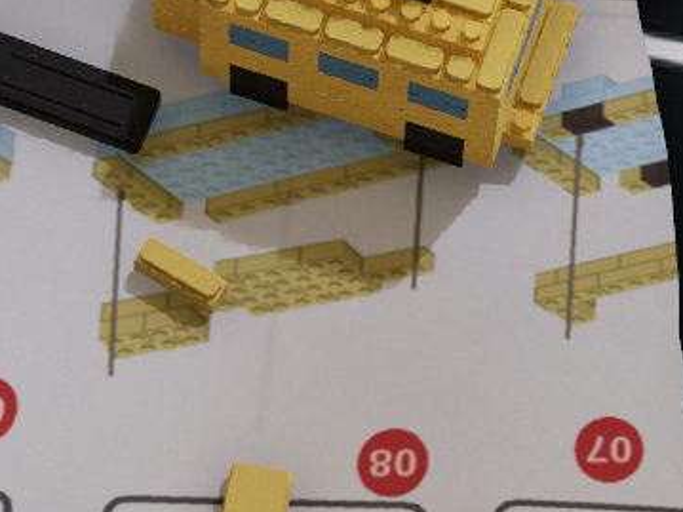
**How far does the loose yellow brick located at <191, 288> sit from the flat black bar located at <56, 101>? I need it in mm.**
31

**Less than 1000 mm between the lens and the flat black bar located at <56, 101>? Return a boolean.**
True

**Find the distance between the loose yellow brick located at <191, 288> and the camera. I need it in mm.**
575

